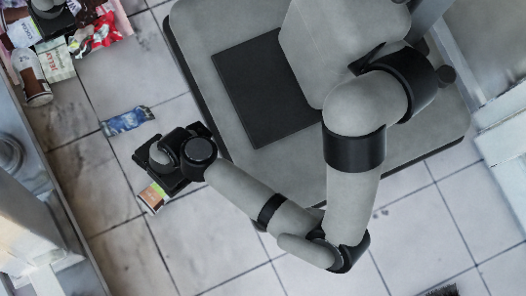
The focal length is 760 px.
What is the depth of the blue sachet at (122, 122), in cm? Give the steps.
Real span ≈ 11.3 cm
Endpoints: (101, 131), (151, 111)
Span in the image = √((151 - 101)² + (131 - 111)²) = 54 px
Depth = focal length × real span / span in the image = 760 × 11.3 / 54 = 159.0 cm
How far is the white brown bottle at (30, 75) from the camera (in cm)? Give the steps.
Real span ≈ 4.8 cm
Endpoints: (19, 80), (41, 71)
Span in the image = √((41 - 19)² + (80 - 71)²) = 24 px
Depth = focal length × real span / span in the image = 760 × 4.8 / 24 = 152.0 cm
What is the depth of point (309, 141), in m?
1.448
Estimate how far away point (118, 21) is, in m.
1.635
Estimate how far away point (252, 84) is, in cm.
144.2
